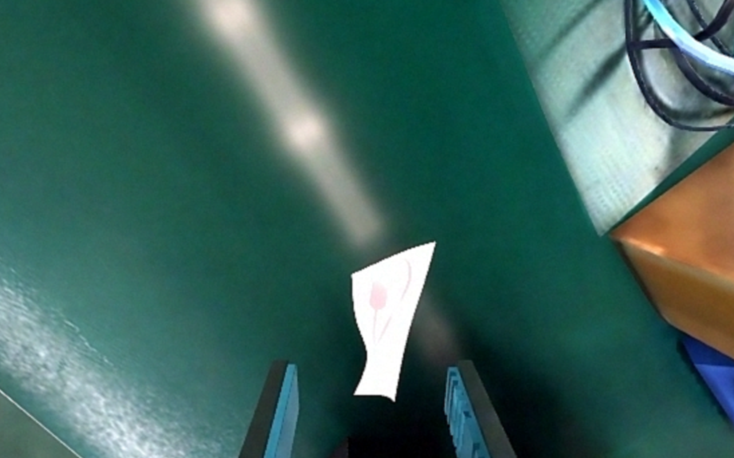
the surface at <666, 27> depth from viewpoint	12.0 cm
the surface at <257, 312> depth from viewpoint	20.6 cm
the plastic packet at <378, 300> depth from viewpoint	20.1 cm
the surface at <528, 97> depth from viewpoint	17.8 cm
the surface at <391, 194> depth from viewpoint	18.9 cm
